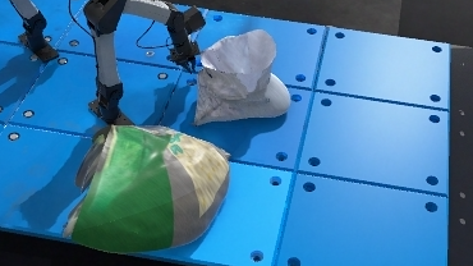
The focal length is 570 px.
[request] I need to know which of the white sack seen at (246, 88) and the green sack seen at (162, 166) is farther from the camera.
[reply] white sack
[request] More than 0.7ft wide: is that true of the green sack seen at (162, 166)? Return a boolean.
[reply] True
